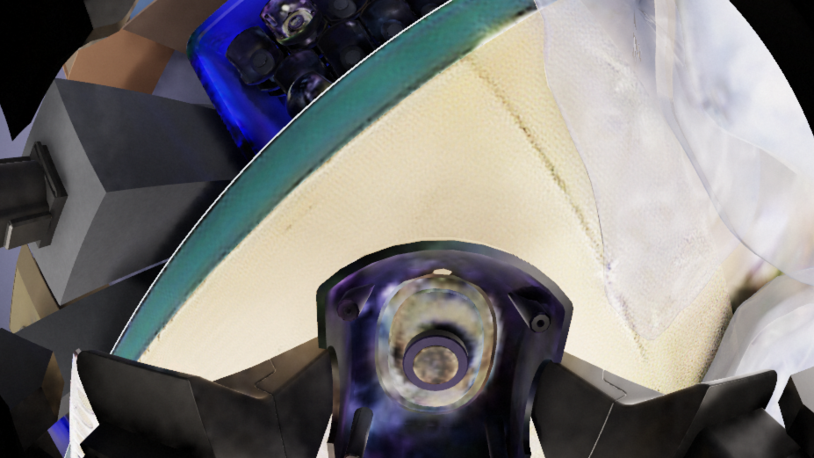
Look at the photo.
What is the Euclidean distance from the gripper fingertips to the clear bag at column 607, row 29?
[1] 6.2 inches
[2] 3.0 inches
[1]
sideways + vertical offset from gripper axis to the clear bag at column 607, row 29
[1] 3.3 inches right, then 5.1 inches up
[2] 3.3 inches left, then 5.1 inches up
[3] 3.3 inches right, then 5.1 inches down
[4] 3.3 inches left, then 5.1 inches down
[1]
